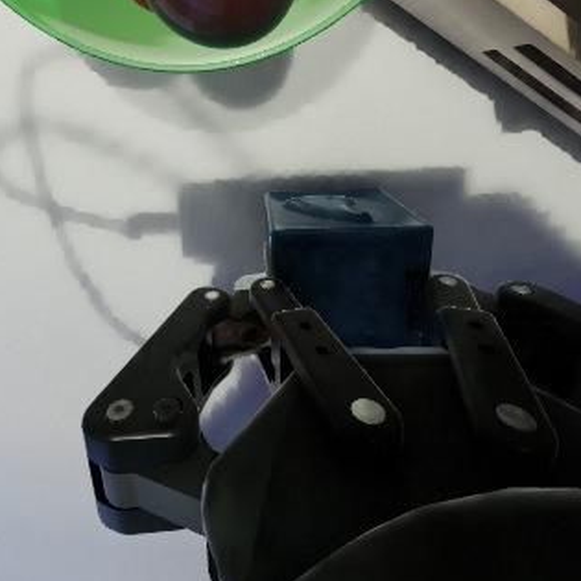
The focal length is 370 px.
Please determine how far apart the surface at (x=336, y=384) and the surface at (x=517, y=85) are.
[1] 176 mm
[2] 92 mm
1

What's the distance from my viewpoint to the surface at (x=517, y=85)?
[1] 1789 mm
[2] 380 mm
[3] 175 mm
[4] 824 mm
3

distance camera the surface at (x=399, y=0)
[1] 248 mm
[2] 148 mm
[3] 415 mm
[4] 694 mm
2

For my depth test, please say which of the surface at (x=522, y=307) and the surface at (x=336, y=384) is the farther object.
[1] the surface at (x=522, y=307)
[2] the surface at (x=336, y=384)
1

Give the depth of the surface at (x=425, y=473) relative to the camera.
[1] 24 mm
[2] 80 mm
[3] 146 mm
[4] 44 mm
2

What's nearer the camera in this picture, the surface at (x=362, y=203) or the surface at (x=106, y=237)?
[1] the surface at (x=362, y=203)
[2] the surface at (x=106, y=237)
1

